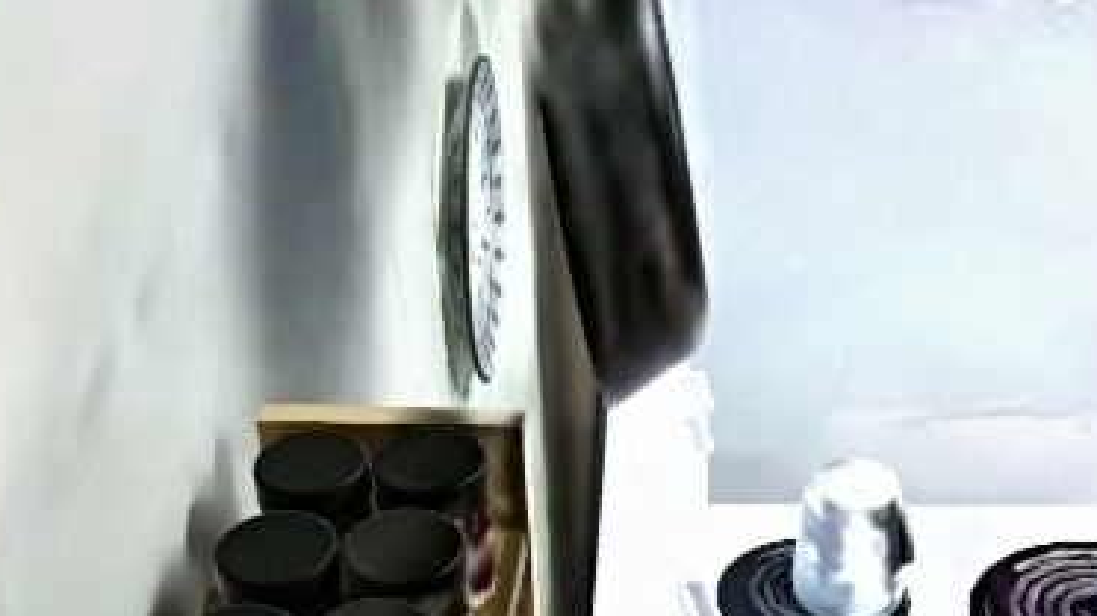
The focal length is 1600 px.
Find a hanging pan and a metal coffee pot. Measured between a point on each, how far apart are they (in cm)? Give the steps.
Hanging pan: at (623, 157), depth ≈ 58.7 cm
Metal coffee pot: at (847, 534), depth ≈ 147.0 cm
Offset across the image ≈ 34.2 cm
Depth offset = 147.0 − 58.7 = 88.3 cm
Total distance = √(offset across the image² + depth offset²) = √(34.2² + 88.3²) = 94.7 cm
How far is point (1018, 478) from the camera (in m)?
1.895
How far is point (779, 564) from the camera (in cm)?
161.2
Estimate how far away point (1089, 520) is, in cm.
163.8
